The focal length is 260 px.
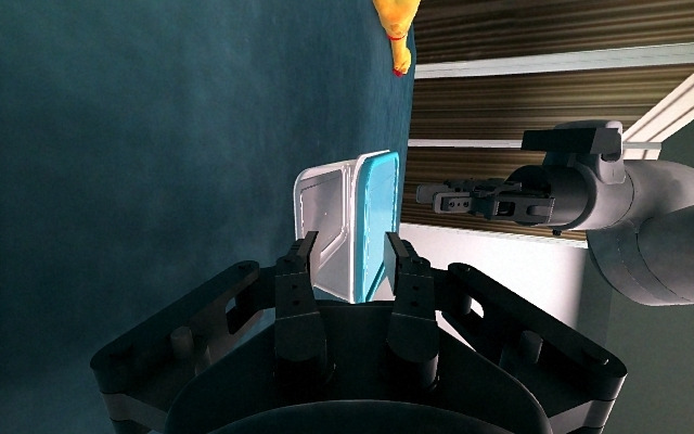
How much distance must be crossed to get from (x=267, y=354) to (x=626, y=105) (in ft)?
4.933

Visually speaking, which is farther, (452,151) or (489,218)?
(452,151)

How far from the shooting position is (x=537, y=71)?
91.3 cm

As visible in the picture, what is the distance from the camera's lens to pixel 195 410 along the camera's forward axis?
0.053 m

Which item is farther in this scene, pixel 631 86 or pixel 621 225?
pixel 631 86

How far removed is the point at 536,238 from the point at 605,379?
1604mm

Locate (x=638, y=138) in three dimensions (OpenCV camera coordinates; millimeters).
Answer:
(1275, -344, 1119)

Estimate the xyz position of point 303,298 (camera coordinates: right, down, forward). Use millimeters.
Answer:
(-14, 26, 80)

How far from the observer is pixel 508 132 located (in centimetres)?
124.5

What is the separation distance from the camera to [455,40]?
91.5 centimetres

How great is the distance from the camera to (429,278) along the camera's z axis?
9.2 centimetres

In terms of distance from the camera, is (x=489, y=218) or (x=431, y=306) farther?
(x=489, y=218)

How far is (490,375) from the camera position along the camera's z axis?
6.1 centimetres

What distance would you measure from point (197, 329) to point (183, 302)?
1.1 centimetres

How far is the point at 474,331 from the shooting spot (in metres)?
0.101

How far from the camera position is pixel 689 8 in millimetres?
713

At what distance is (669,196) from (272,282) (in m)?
0.436
